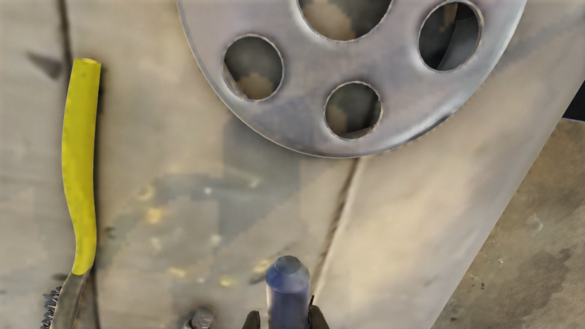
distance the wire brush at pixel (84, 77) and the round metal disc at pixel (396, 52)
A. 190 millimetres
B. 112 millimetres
B
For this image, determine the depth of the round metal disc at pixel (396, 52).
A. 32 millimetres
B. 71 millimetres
B
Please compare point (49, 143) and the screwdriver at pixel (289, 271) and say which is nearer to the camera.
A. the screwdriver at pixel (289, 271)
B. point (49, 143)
A
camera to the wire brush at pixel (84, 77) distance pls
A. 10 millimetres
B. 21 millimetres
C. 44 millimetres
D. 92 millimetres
D
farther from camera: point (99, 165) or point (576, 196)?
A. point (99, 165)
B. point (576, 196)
B
